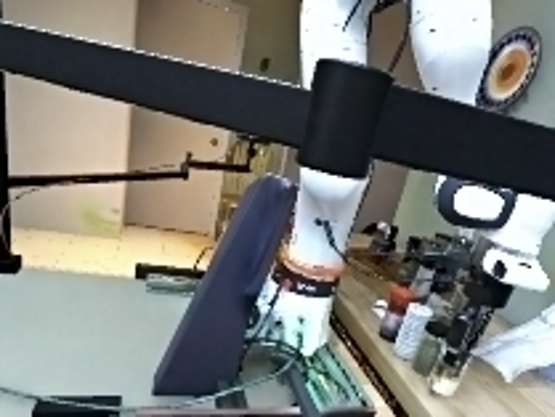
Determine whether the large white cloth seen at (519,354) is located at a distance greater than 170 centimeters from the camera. Nope.
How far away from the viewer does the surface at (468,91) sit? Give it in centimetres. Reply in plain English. The z-distance from the camera to the surface at (468,91) is 66.4 centimeters.
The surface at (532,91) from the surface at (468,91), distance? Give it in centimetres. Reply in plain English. As the crow flies, the surface at (532,91) to the surface at (468,91) is 76.8 centimeters.
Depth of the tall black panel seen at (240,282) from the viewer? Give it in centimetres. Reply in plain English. The camera sees the tall black panel seen at (240,282) at a depth of 58.3 centimeters.
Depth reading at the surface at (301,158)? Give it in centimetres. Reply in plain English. From where the picture was taken, the surface at (301,158) is about 14.5 centimeters away.
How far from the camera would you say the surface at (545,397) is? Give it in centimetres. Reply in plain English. The distance from the camera to the surface at (545,397) is 74.1 centimeters.
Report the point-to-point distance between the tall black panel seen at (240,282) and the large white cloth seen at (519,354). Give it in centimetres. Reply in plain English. A straight line from the tall black panel seen at (240,282) to the large white cloth seen at (519,354) would be 60.5 centimeters long.
